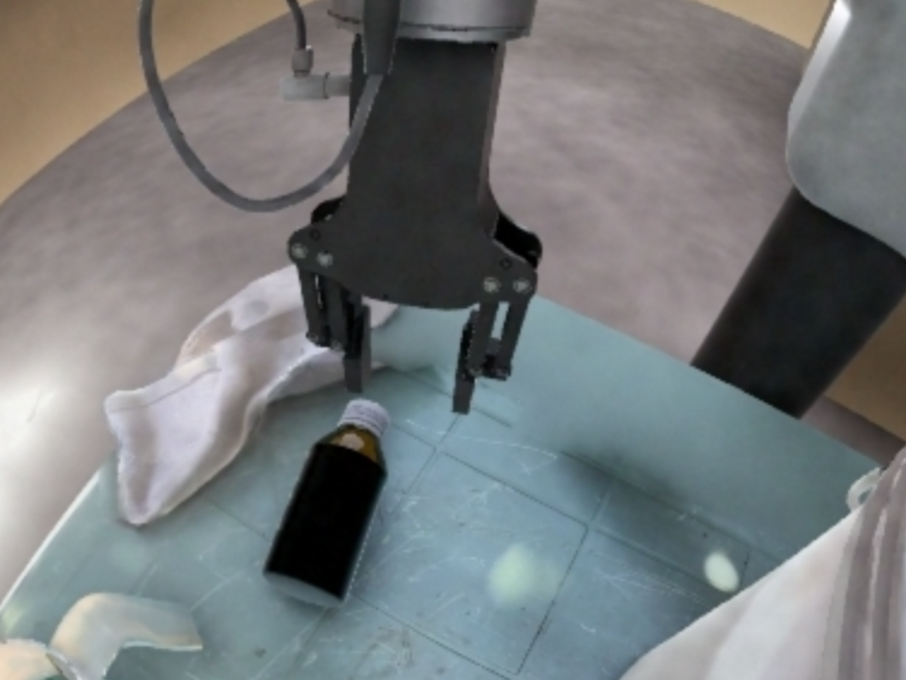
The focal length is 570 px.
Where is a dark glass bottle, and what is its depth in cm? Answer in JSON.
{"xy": [340, 519], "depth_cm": 28.6}
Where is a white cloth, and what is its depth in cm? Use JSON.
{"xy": [225, 411], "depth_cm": 33.0}
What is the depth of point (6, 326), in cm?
120.3
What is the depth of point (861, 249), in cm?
33.9
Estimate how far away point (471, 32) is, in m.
0.119
